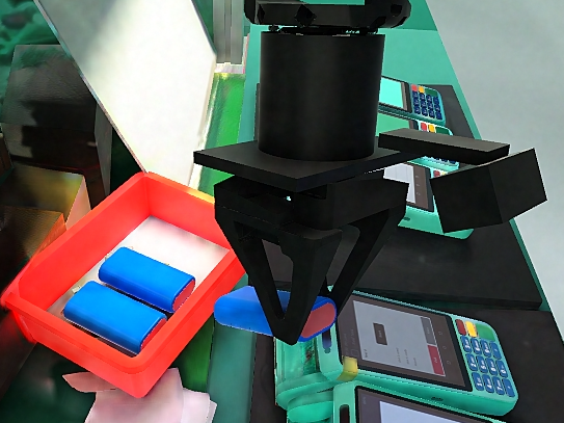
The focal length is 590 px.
> Figure out the depth difference between the spot at pixel [256, 43] and the closer red bin seen at [134, 204]
14.8 inches
> What is the distance between the camera and the spot at pixel [342, 290]?
12.8 inches
> Depth check: is the spot at pixel [115, 96] in front of the spot at pixel [490, 175] from the camera's point of view?
no
> The blue battery seen at [172, 282]: less than 8.6 inches from camera?
no
> I want to know how far the blue battery seen at [172, 282] is from the spot at pixel [490, 175].
10.9 inches
> How far from the camera would you say the spot at pixel [45, 296] is?
17.0 inches
